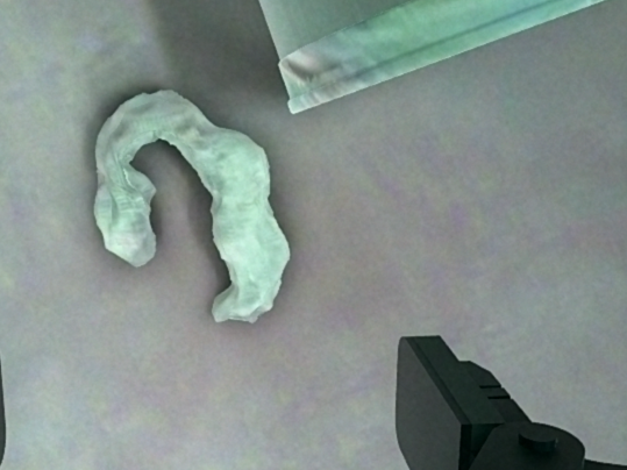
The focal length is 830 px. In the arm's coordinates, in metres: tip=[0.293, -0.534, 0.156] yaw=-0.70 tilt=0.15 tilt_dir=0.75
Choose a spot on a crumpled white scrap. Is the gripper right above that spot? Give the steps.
Crumpled white scrap: pixel (246, 223)
Spot straight below the gripper: (198, 307)
Gap right in the picture: about 0.013 m
Gap up in the picture: about 0.025 m
Picture right, in the arm's axes = (cos(yaw), sin(yaw)) = (cos(-0.70), sin(-0.70)) = (0.765, -0.644)
Picture up, in the arm's axes = (-sin(yaw), cos(yaw)) = (0.644, 0.765)
Move = gap right * picture right + gap up * picture up = 0.013 * (0.765, -0.644) + 0.025 * (0.644, 0.765) = (0.026, 0.011) m
New position = tip + move = (0.293, -0.534) + (0.026, 0.011) = (0.319, -0.523) m
Length of the move = sqrt(0.026^2 + 0.011^2) = 0.028 m
Lined up (within 0.02 m)? 0.028 >= 0.02, so no
